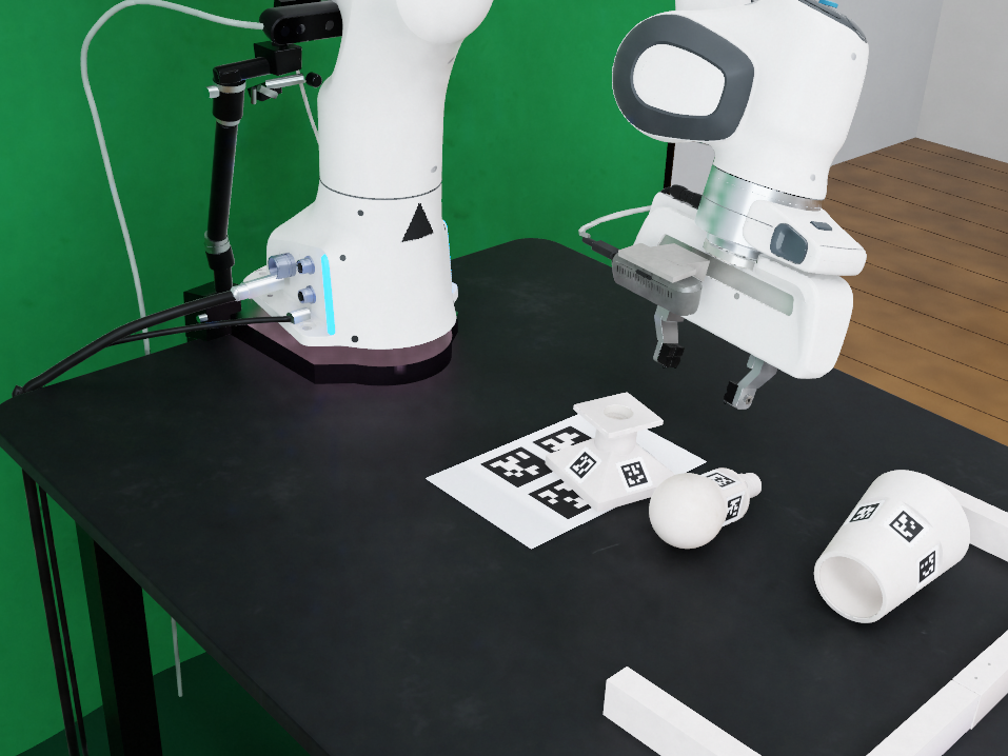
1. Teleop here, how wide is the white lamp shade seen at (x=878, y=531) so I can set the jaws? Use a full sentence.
The white lamp shade seen at (x=878, y=531) is approximately 0.075 m in width.
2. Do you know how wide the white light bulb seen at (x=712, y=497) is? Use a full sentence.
To grasp the white light bulb seen at (x=712, y=497), the gripper must open about 0.051 m.
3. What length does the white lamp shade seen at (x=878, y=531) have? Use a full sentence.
The longest visible dimension of the white lamp shade seen at (x=878, y=531) is 0.122 m.
